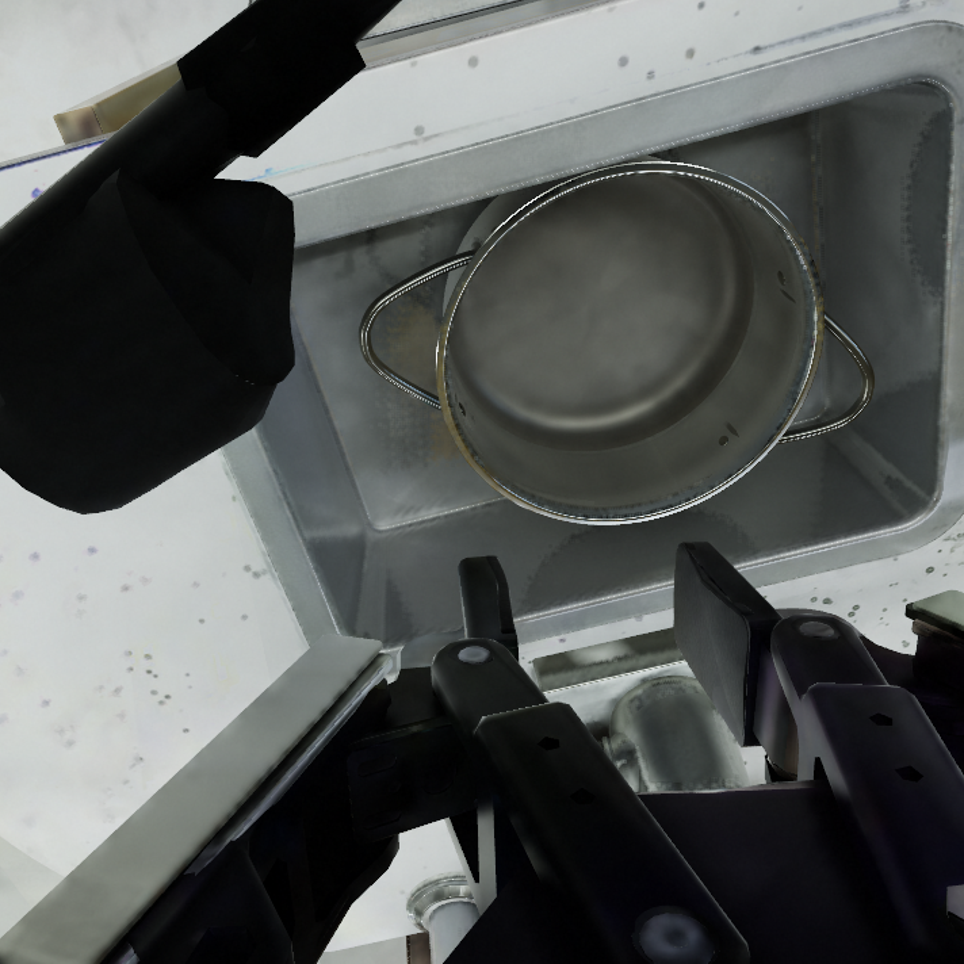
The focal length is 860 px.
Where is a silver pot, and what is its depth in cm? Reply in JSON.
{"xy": [639, 313], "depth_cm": 34.2}
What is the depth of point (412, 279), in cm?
27.3
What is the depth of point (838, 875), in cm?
8.2
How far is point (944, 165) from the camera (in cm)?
25.7
